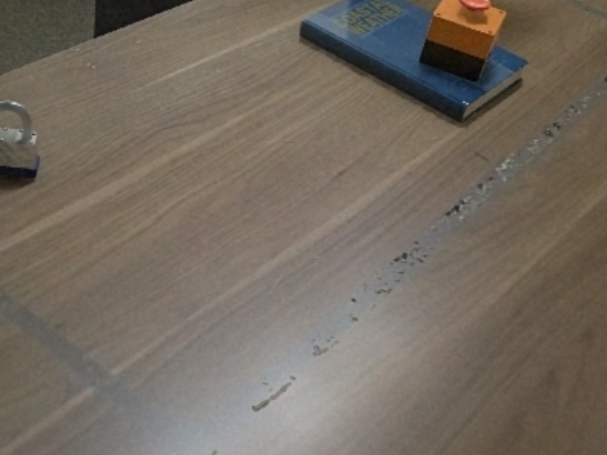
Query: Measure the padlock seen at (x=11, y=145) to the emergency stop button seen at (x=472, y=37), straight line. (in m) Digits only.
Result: 0.550
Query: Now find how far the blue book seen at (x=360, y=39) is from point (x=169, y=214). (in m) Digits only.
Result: 0.413
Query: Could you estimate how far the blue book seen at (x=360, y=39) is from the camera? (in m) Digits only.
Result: 1.169
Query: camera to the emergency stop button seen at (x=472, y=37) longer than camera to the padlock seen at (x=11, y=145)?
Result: Yes
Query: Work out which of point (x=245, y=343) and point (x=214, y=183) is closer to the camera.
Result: point (x=245, y=343)
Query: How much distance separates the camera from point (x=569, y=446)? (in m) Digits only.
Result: 0.755
